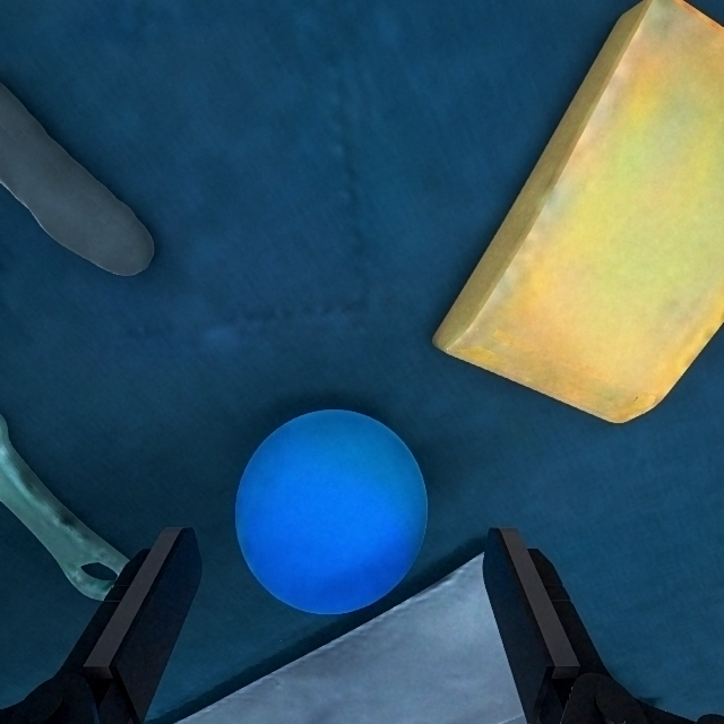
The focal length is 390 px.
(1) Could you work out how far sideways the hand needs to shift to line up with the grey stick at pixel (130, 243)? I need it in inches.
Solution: 2.4 in to the left or so.
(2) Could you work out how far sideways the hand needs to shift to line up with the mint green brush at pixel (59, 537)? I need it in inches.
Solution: 5.1 in to the left or so.
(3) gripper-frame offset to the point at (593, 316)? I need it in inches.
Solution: In the end effector's frame, the offset from the fingertips to the point at (593, 316) is 2.9 in to the right, 2.5 in up and 0.8 in forward.
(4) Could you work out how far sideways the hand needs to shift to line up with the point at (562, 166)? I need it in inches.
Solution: 2.3 in to the right or so.
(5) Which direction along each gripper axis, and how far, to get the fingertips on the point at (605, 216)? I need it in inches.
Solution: You'd move 2.8 in to the right, 3.6 in up and 0.9 in forward.
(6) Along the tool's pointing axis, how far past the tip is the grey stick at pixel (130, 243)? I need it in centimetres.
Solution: About 2.8 cm.
